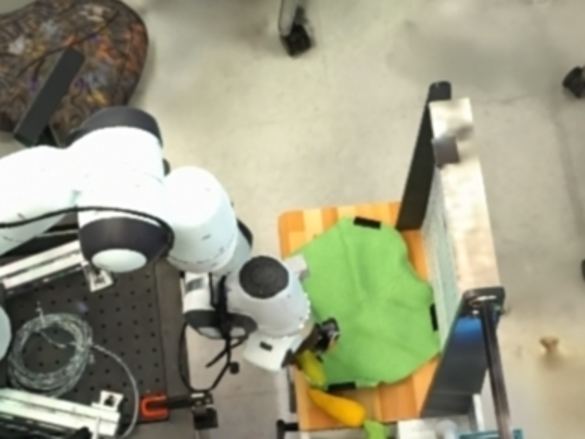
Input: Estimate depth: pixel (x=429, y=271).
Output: Its depth is about 2.89 m.
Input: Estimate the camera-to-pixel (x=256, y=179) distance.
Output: That's 3.63 m.
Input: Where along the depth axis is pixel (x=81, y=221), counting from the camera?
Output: 2.15 m or so.
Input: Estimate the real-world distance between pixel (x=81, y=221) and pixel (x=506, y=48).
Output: 1.82 m
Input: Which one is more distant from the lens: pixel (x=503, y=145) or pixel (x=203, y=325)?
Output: Pixel (x=503, y=145) is further.
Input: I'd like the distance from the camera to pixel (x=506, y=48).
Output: I'd estimate 3.77 m.
